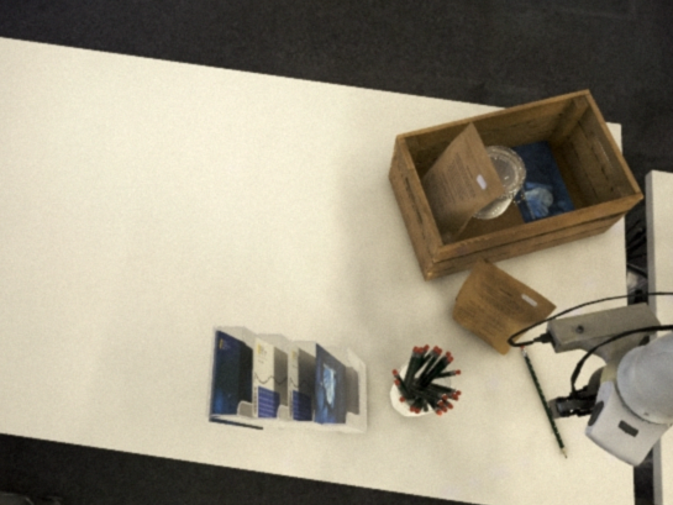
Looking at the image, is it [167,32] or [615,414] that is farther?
[167,32]

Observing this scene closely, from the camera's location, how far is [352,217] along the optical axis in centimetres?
103.6

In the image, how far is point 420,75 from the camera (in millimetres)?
2062

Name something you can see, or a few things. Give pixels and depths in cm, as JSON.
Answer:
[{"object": "clear leaflet stand", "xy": [358, 416], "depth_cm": 84.4}, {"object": "wooden crate", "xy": [606, 188], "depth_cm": 98.1}]

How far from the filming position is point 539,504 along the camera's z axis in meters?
0.860

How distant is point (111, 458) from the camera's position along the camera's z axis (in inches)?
61.22

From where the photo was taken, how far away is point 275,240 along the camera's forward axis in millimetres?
1016

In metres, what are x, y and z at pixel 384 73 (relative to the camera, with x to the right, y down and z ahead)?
(0.176, -0.650, 2.063)

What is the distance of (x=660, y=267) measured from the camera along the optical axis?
993 mm

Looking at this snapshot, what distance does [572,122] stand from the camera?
101.6 centimetres

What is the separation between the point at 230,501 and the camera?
1.519 meters

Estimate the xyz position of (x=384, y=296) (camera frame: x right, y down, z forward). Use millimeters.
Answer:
(84, 78, 980)

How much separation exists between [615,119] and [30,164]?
186.1 centimetres

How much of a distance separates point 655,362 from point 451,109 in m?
0.706

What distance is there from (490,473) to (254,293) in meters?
0.487

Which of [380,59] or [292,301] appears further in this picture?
[380,59]

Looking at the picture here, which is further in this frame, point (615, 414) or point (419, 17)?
point (419, 17)

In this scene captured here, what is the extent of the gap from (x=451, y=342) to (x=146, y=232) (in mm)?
573
